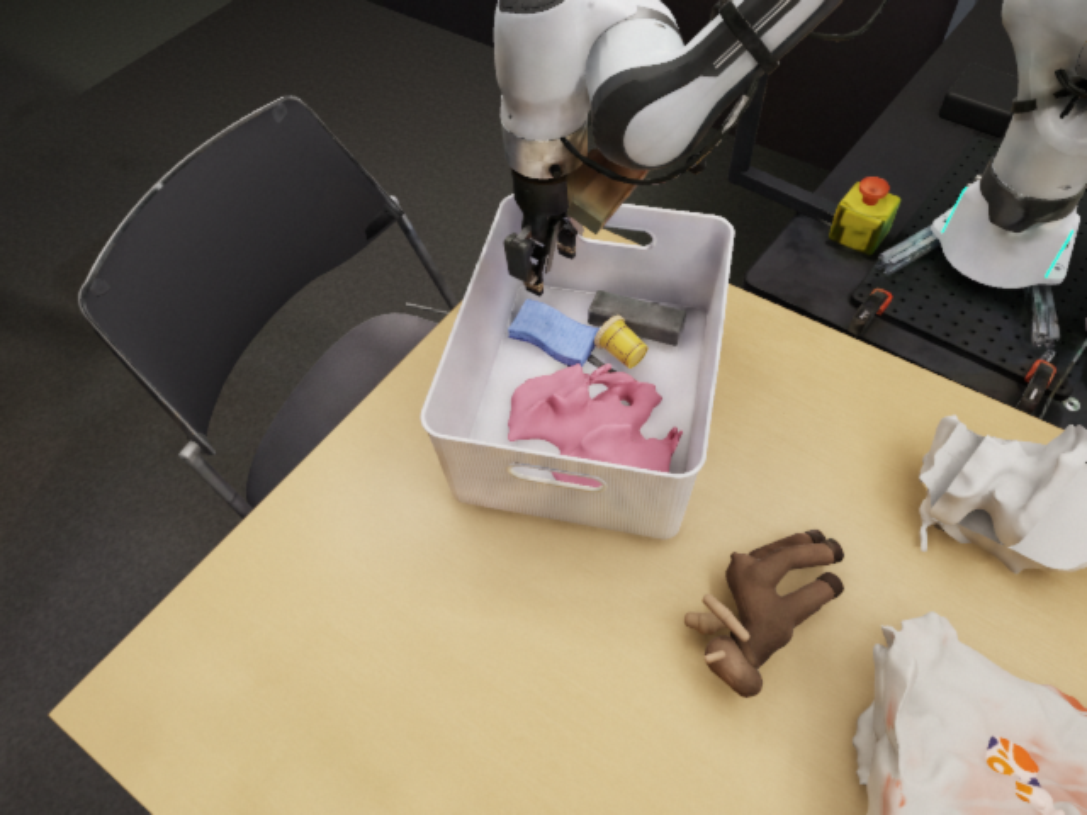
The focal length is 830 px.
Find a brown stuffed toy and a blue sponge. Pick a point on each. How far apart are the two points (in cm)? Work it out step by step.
Brown stuffed toy: pixel (765, 615), depth ≈ 81.9 cm
Blue sponge: pixel (534, 323), depth ≈ 109.9 cm
Difference across the image ≈ 39.2 cm
Depth difference = 109.9 − 81.9 = 28.0 cm
Total distance = √(difference across the image² + depth difference²) = √(39.2² + 28.0²) = 48.2 cm
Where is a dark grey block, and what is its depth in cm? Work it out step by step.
Position in the image: (642, 325)
Edge pixels: (589, 305), (683, 329)
Apparent size = √((683 − 589)² + (329 − 305)²) = 97 px
Physical size ≈ 12.8 cm
Depth = focal length × physical size ÷ apparent size = 830 × 12.8 ÷ 97 = 109.5 cm
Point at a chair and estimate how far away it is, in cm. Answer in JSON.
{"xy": [206, 245], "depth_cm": 108.6}
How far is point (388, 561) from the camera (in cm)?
93.1
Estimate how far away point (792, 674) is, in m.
0.84
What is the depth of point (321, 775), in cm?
79.9
